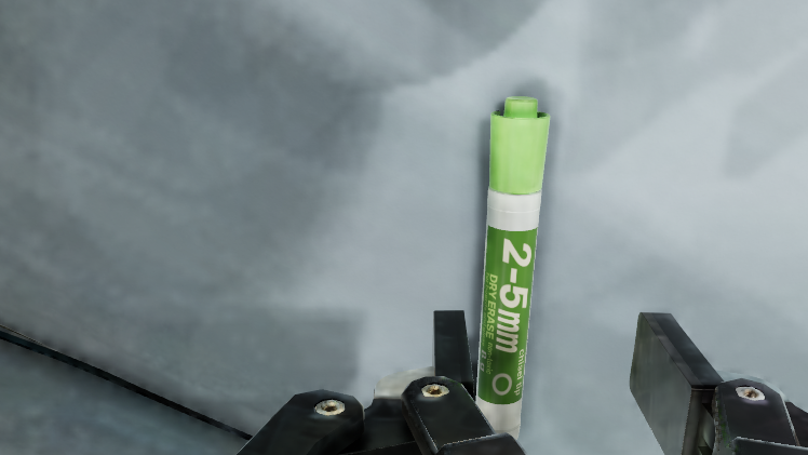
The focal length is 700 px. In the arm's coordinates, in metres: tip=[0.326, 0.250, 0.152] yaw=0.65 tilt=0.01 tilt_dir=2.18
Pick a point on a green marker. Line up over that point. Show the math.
Green marker: at (496, 380)
Where the gripper would land: (519, 269)
Gap right in the picture: about -0.005 m
Gap up in the picture: about -0.040 m
Picture right, in the arm's axes = (cos(yaw), sin(yaw)) = (cos(0.65), sin(0.65)) = (0.796, 0.605)
Picture up, in the arm's axes = (-sin(yaw), cos(yaw)) = (-0.605, 0.796)
Move = gap right * picture right + gap up * picture up = -0.005 * (0.796, 0.605) + (-0.040) * (-0.605, 0.796) = (0.020, -0.035) m
Goal = tip + move = (0.326, 0.250) + (0.020, -0.035) = (0.346, 0.215) m
Distance to move = sqrt(0.020^2 + (-0.035)^2) = 0.040 m
Lined up before moving (within 0.02 m)? 0.040 >= 0.02, so no
